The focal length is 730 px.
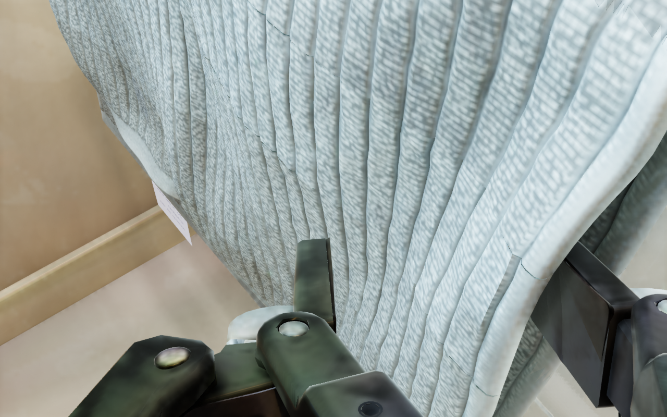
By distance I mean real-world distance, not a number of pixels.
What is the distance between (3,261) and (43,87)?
242mm

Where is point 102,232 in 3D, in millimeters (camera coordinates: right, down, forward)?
(-288, 30, 916)

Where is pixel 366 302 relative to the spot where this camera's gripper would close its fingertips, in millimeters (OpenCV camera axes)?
(-10, 19, 90)

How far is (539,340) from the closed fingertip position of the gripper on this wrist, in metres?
0.055

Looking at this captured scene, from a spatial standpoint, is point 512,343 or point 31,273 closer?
point 512,343

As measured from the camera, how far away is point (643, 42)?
108 mm

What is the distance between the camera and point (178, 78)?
30.5cm

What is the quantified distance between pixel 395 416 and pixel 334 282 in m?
0.196

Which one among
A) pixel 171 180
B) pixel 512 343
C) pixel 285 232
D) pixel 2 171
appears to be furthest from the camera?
pixel 2 171

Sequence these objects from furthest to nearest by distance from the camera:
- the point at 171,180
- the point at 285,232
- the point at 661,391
the point at 171,180
the point at 285,232
the point at 661,391

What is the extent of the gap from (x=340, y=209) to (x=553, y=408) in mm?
123

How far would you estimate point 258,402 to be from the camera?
112mm

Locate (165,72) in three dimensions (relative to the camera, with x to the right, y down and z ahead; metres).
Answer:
(-0.071, -0.058, 0.311)

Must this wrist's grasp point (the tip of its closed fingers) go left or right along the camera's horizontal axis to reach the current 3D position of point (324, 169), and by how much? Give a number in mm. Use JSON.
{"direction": "left", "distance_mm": 24}

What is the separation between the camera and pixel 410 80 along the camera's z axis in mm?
156

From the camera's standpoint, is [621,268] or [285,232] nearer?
[621,268]

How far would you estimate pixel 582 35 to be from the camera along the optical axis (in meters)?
0.116

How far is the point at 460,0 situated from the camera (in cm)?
13.3

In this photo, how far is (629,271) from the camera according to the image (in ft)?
0.642

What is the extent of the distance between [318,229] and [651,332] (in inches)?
5.96

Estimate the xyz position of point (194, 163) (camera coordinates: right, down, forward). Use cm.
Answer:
(-6.5, -2.1, 34.5)

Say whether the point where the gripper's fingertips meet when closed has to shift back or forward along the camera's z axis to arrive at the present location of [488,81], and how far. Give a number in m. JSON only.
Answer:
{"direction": "back", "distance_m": 0.025}

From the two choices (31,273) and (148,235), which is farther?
(148,235)

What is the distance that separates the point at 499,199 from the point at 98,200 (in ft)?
2.575

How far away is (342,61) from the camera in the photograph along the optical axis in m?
0.169

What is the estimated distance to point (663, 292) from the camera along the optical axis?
0.135 meters

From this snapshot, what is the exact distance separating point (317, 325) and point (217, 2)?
126 millimetres
